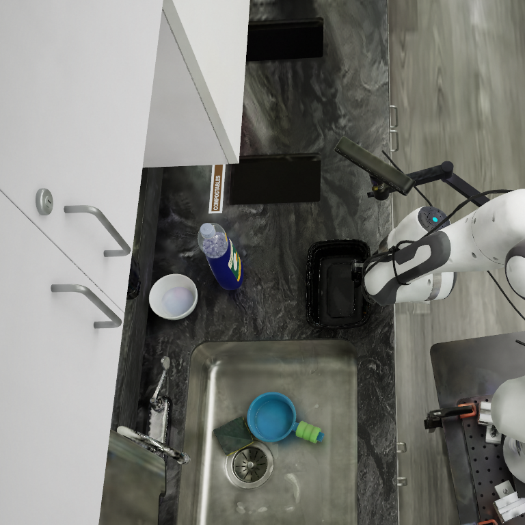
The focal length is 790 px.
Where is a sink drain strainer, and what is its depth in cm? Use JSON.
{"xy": [248, 464], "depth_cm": 190.4}
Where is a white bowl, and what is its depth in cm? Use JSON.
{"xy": [171, 288], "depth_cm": 192.5}
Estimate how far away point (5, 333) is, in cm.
62.6
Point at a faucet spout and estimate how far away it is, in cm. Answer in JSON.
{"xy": [178, 455], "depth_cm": 151.8}
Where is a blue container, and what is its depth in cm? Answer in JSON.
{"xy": [279, 422], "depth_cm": 192.7}
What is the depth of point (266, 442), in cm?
191.5
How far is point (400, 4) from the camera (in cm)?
332.4
